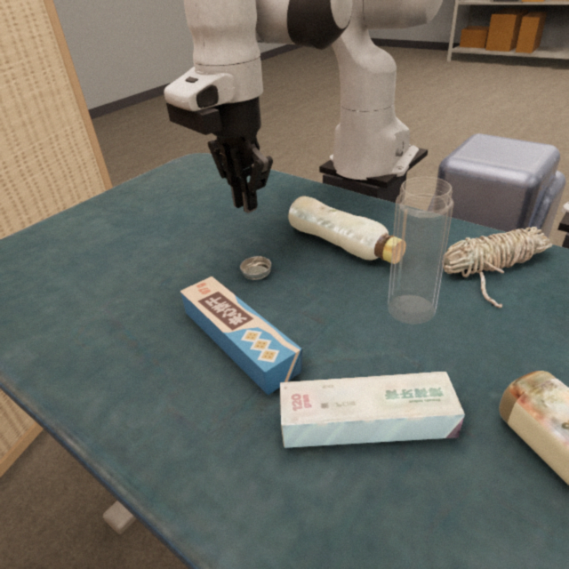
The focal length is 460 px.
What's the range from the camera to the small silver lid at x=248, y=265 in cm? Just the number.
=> 77.7
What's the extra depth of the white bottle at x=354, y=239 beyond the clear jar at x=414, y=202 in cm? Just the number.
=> 20.4
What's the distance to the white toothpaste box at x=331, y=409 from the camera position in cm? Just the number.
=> 48.8
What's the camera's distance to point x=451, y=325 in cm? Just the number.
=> 63.3
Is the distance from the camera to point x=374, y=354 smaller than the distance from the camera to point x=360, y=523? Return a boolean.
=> False
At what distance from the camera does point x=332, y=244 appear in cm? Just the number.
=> 81.8
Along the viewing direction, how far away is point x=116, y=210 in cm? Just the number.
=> 98.3
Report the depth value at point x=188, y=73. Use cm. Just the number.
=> 61.2
